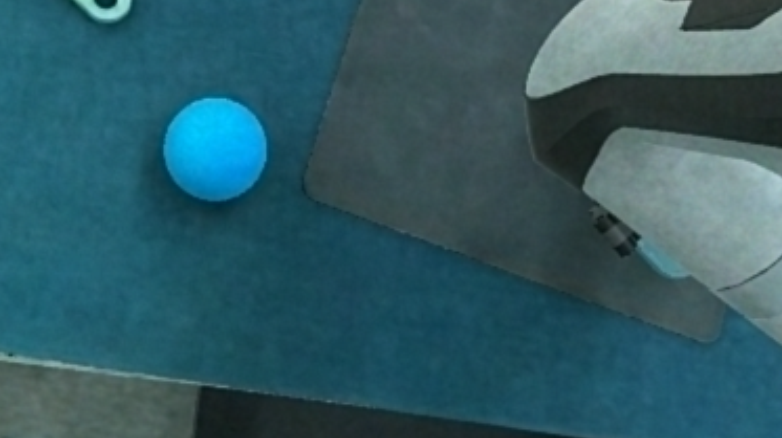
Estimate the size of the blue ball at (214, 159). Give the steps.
Real size ≈ 6.3 cm
Endpoints: (214, 98), (214, 201)
Apparent size = 201 − 98 = 103 px
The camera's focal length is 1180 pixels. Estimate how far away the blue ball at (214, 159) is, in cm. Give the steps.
Distance from the camera = focal length × real size ÷ apparent size = 1180 × 6.3 ÷ 103 = 72.2 cm
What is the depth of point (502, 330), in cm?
76.9
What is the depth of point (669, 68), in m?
0.392
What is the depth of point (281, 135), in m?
0.785
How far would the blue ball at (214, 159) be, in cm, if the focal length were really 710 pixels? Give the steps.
Distance from the camera = focal length × real size ÷ apparent size = 710 × 6.3 ÷ 103 = 43.4 cm
